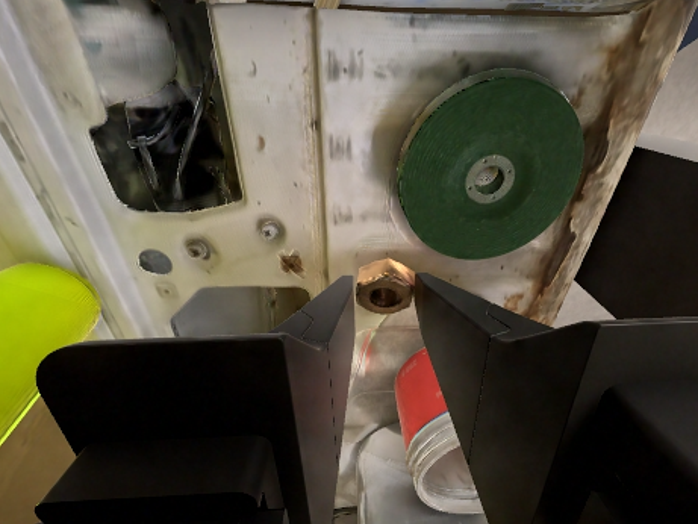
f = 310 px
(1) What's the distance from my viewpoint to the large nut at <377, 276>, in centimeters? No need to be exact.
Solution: about 10 centimeters
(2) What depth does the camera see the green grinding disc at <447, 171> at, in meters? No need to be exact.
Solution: about 0.17 meters
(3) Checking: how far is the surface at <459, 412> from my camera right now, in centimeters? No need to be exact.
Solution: about 7 centimeters
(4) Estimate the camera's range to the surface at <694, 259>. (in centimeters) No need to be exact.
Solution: about 22 centimeters
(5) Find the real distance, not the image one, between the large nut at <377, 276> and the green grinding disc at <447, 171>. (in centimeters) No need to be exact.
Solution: about 9 centimeters
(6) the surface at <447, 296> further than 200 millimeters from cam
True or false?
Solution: false
